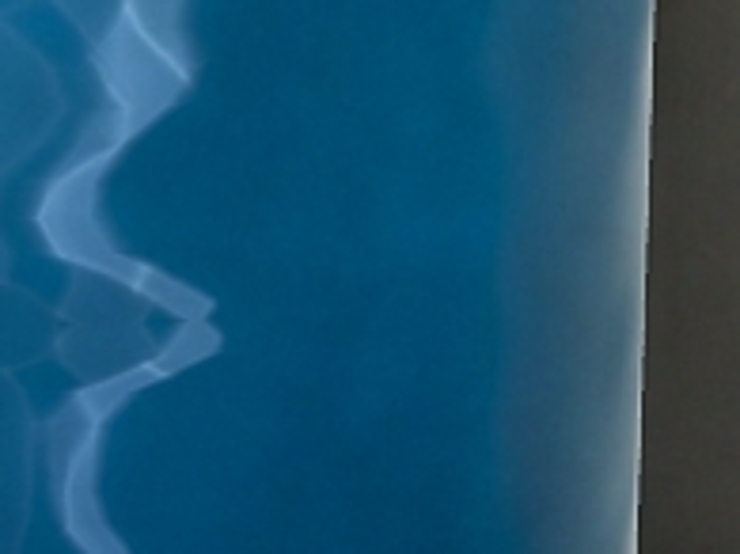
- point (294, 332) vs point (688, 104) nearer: point (294, 332)
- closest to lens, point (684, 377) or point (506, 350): point (506, 350)
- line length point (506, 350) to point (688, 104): 4 centimeters
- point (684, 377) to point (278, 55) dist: 6 centimeters
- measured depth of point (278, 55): 8 centimeters
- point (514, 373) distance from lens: 9 centimeters
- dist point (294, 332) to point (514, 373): 1 centimeter
